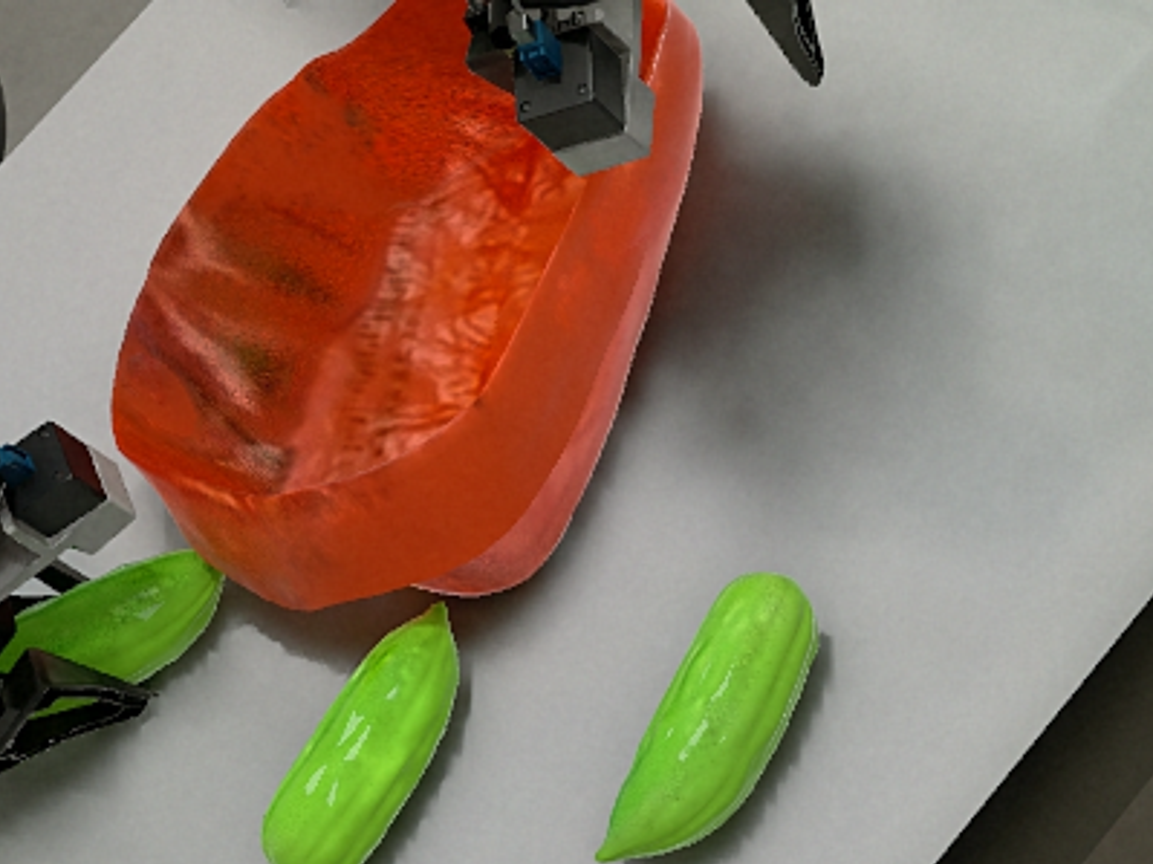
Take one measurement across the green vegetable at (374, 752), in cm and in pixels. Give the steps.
Physical size ~ 4.4 cm
Opposite edges: (323, 719), (418, 781)
Size in the image = sqrt((418 - 323)**2 + (781 - 719)**2) = 113 px
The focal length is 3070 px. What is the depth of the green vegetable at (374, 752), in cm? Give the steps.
Distance from the camera = focal length * physical size / size in the image = 3070 * 4.4 / 113 = 119.5 cm
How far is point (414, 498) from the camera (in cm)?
114.8
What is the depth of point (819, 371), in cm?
123.3
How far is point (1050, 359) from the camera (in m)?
1.197
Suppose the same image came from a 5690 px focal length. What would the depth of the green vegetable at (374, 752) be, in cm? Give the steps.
Distance from the camera = focal length * physical size / size in the image = 5690 * 4.4 / 113 = 221.6 cm
